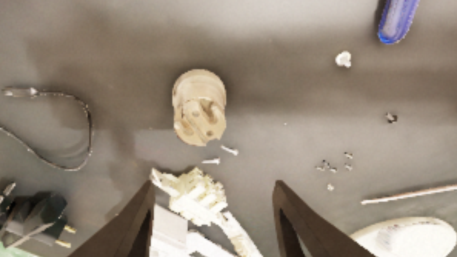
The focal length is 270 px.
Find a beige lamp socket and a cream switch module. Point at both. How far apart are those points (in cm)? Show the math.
Beige lamp socket: at (210, 97), depth ~ 17.8 cm
Cream switch module: at (205, 199), depth ~ 25.5 cm
Gap across the image ~ 7.6 cm
Depth gap = 25.5 - 17.8 = 7.7 cm
Distance = sqrt(gap across the image**2 + depth gap**2) = sqrt(7.6**2 + 7.7**2) = 10.8 cm
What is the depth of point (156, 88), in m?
0.211
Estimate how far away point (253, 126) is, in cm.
23.6
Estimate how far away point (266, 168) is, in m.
0.269
